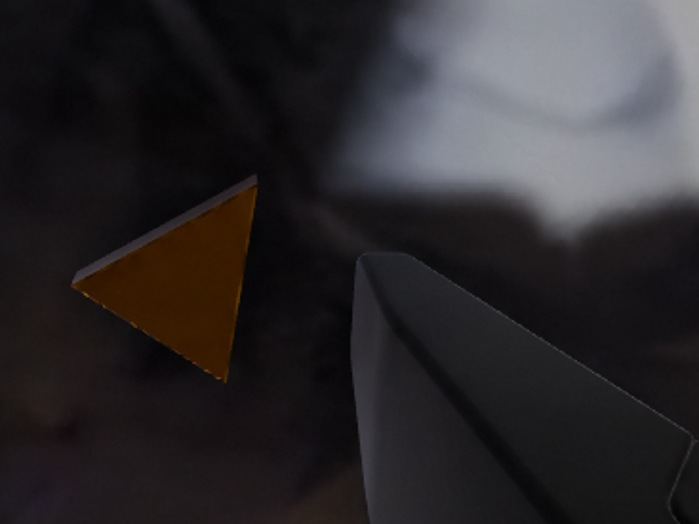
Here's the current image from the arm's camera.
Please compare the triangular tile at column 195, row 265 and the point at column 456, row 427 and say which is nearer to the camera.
the point at column 456, row 427

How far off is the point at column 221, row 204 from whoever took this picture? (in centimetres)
9.1 centimetres

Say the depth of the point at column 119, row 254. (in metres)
0.093 metres

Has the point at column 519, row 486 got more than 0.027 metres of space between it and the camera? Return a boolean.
true

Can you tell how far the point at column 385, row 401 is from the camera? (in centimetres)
7.1 centimetres

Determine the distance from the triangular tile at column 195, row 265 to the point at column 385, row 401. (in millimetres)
29 millimetres

